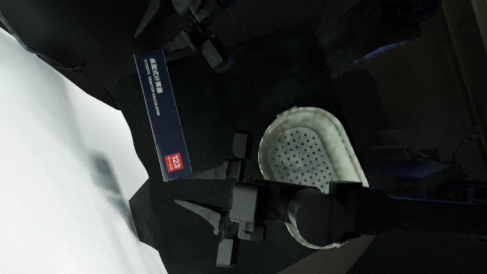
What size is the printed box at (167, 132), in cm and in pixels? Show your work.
Physical span ≈ 17.7 cm
Edge pixels: (148, 51), (178, 177)
Span in pixels = √((178 - 148)² + (177 - 51)²) = 130 px
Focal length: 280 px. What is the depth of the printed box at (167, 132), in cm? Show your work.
Distance from the camera = focal length · physical span / span in pixels = 280 · 17.7 / 130 = 38.1 cm
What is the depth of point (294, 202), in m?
0.337
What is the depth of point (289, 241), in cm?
63.2
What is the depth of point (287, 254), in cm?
62.9
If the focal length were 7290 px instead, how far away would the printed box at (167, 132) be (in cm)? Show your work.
Distance from the camera = focal length · physical span / span in pixels = 7290 · 17.7 / 130 = 992.6 cm
